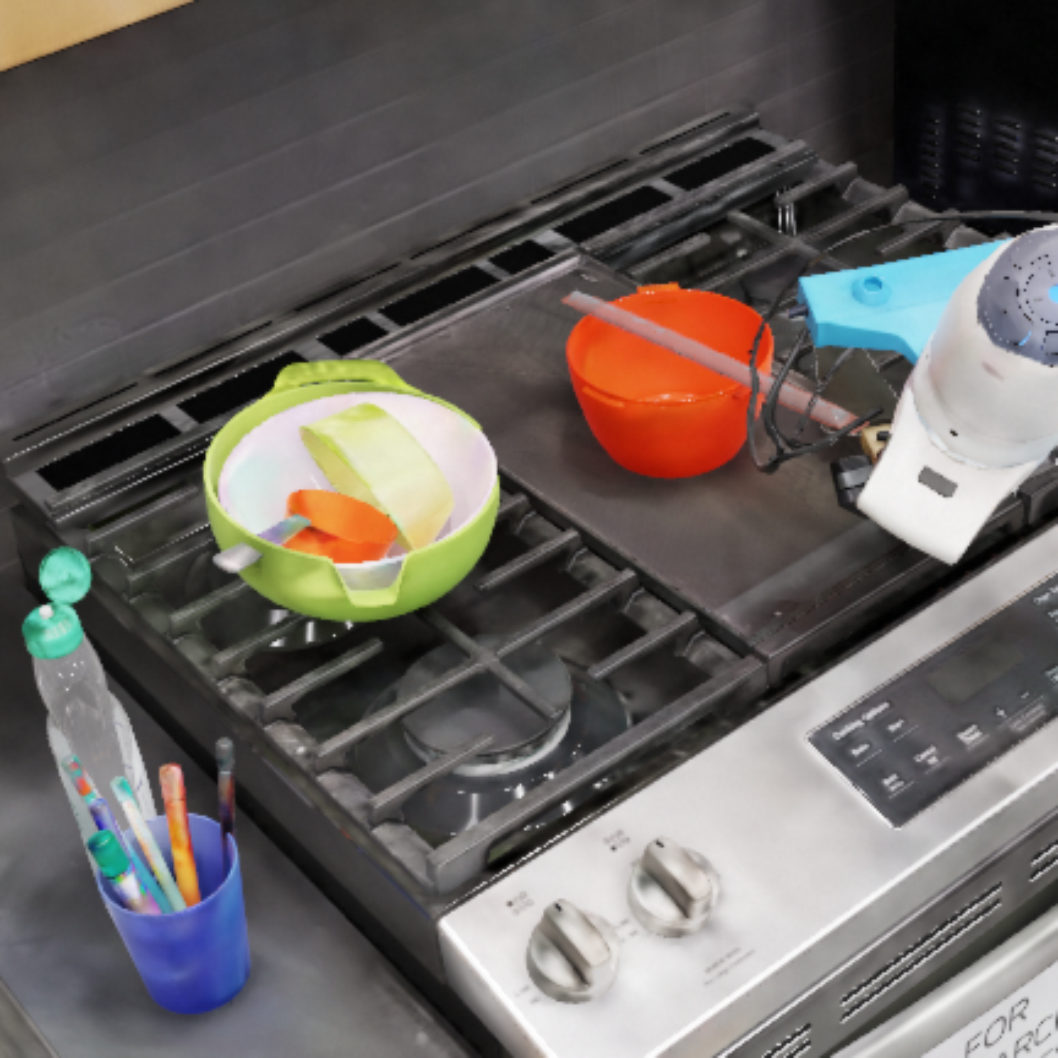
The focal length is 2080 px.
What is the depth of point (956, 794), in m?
1.23
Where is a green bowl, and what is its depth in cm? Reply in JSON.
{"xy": [322, 589], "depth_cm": 125.0}
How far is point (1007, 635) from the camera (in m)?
1.31
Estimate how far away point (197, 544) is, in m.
1.40
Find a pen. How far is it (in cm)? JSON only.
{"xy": [126, 797], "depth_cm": 120.1}
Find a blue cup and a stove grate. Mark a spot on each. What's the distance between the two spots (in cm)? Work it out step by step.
Blue cup: at (206, 941), depth ≈ 117.5 cm
Stove grate: at (336, 780), depth ≈ 123.2 cm
Offset in the image plane ≈ 10.8 cm
Depth offset = 123.2 - 117.5 = 5.7 cm
Distance = sqrt(offset in the image plane^2 + depth offset^2) = sqrt(10.8^2 + 5.7^2) = 12.2 cm
